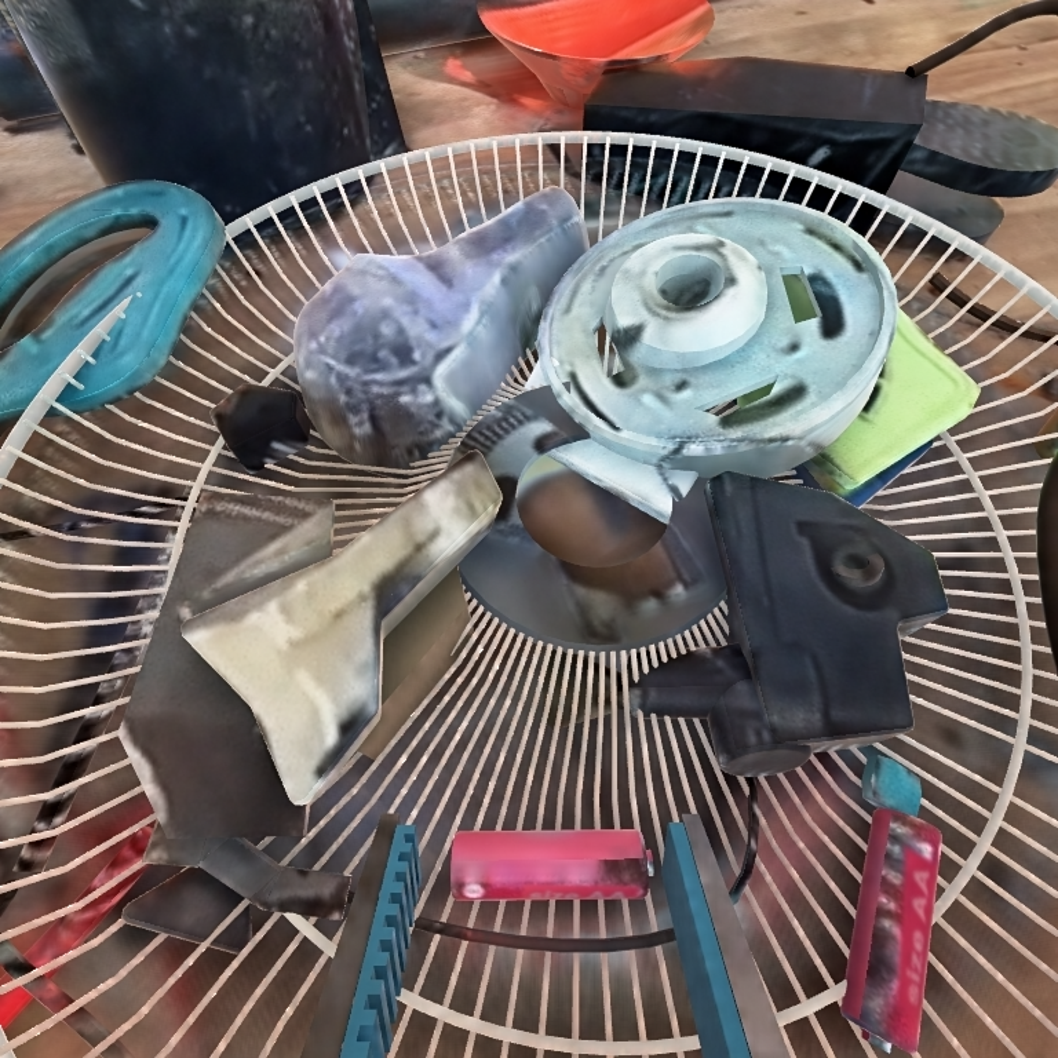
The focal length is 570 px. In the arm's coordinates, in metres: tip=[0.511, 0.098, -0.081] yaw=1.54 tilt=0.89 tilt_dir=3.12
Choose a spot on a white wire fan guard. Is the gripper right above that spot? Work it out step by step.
White wire fan guard: at (507, 576)
Spot straight below the gripper: (539, 845)
Error right in the image ≈ -0.008 m
Error up in the image ≈ 0.065 m
Image right, in the arm's axes = (cos(yaw), sin(yaw)) = (cos(1.54), sin(1.54)) = (0.031, 1.000)
Image up, in the arm's axes = (-sin(yaw), cos(yaw)) = (-1.000, 0.031)
Move = error right × image right + error up × image up = -0.008 × (0.031, 1.000) + 0.065 × (-1.000, 0.031) = (-0.065, -0.006) m
Goal = tip + move = (0.511, 0.098) + (-0.065, -0.006) = (0.446, 0.092) m
Length of the move = √((-0.065)² + (-0.006)²) = 0.065 m
Lined up (within 0.02 m)? 0.065 ≥ 0.02, so no
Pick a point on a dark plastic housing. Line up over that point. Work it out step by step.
Dark plastic housing: at (791, 697)
Spot straight below the gripper: (539, 845)
Error right in the image ≈ 0.060 m
Error up in the image ≈ 0.031 m
Image right, in the arm's axes = (cos(yaw), sin(yaw)) = (cos(1.54), sin(1.54)) = (0.031, 1.000)
Image up, in the arm's axes = (-sin(yaw), cos(yaw)) = (-1.000, 0.031)
Move = error right × image right + error up × image up = 0.060 × (0.031, 1.000) + 0.031 × (-1.000, 0.031) = (-0.029, 0.061) m
Goal = tip + move = (0.511, 0.098) + (-0.029, 0.061) = (0.482, 0.159) m
Length of the move = √((-0.029)² + 0.061²) = 0.068 m
Already lined up (within 0.02 m)? 0.068 ≥ 0.02, so no
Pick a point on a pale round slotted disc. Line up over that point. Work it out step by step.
Pale round slotted disc: at (685, 291)
Spot straight below the gripper: (539, 845)
Error right in the image ≈ 0.049 m
Error up in the image ≈ 0.161 m
Image right, in the arm's axes = (cos(yaw), sin(yaw)) = (cos(1.54), sin(1.54)) = (0.031, 1.000)
Image up, in the arm's axes = (-sin(yaw), cos(yaw)) = (-1.000, 0.031)
Move = error right × image right + error up × image up = 0.049 × (0.031, 1.000) + 0.161 × (-1.000, 0.031) = (-0.159, 0.054) m
Goal = tip + move = (0.511, 0.098) + (-0.159, 0.054) = (0.352, 0.152) m
Length of the move = √((-0.159)² + 0.054²) = 0.168 m
Already lined up (within 0.02 m)? 0.168 ≥ 0.02, so no
